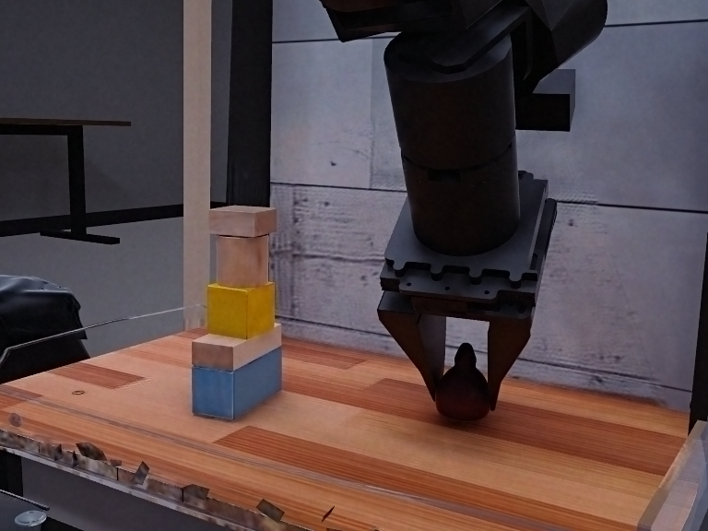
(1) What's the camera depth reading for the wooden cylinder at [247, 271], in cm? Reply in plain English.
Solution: Relative to the camera, the wooden cylinder at [247, 271] sits at a depth of 45.5 cm.
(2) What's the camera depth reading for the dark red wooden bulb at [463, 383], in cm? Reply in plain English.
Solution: The range from the camera to the dark red wooden bulb at [463, 383] is 44.7 cm.
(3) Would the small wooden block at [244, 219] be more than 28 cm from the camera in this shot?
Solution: Yep
